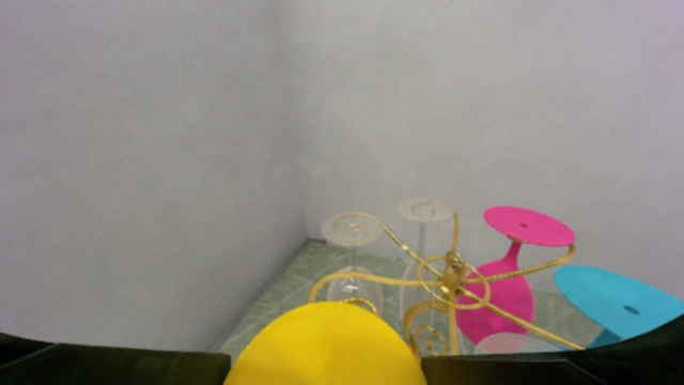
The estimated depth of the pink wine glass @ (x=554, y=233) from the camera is 20.5 centimetres.
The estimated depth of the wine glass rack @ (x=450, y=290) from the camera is 17.8 centimetres.
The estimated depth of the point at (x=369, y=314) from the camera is 9.9 centimetres.
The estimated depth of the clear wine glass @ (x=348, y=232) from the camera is 22.0 centimetres.
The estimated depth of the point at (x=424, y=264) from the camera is 20.5 centimetres.
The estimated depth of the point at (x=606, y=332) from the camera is 14.4 centimetres.
